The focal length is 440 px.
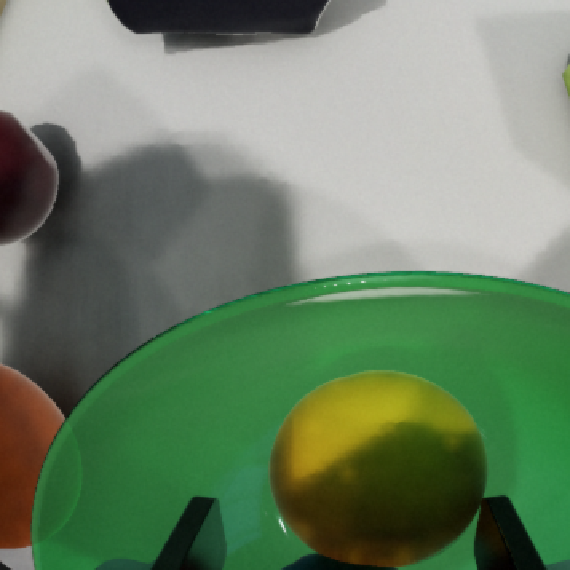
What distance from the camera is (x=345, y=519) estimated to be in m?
0.093

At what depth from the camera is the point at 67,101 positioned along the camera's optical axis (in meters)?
0.172

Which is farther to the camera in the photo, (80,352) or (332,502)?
(80,352)

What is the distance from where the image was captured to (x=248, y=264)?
0.151m

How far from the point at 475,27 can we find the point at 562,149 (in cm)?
5.7

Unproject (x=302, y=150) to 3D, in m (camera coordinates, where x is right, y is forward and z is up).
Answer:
(0.006, 0.147, 0.046)

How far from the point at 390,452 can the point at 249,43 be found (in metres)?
0.148

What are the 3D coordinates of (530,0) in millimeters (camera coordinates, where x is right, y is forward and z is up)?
(95, 128, 110)

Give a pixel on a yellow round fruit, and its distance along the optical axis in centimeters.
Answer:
(348, 486), 9.4 centimeters

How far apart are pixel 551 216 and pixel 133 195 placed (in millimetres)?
153

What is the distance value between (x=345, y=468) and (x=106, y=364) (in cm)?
10.8

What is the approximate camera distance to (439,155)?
13.7 cm

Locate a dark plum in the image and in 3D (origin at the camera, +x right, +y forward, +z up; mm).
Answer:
[2, 163], at (-100, 129, 37)

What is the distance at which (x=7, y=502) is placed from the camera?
110 millimetres

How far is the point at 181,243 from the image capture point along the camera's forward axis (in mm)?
157

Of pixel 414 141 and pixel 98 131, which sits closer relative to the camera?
pixel 414 141

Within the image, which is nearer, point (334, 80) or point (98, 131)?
point (334, 80)

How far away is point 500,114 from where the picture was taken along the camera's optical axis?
132 millimetres

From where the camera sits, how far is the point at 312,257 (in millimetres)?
146
